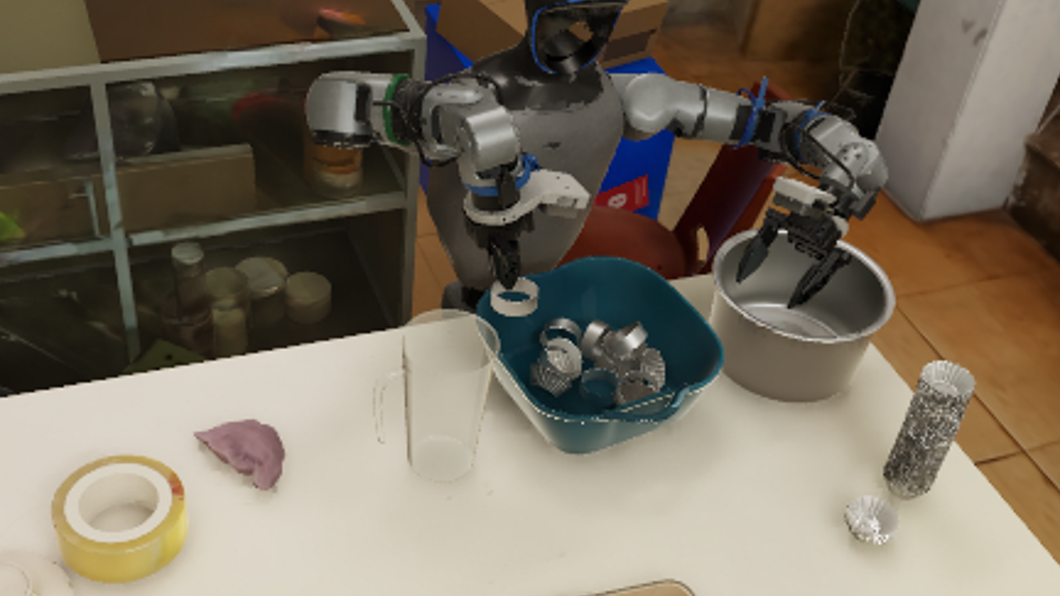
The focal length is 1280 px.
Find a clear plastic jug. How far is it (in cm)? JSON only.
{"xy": [435, 337], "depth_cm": 136.3}
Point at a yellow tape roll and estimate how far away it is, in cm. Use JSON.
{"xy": [79, 508], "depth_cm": 128.7}
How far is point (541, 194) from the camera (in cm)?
124.3
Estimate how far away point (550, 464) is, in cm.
143.3
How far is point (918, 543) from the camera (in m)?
1.386
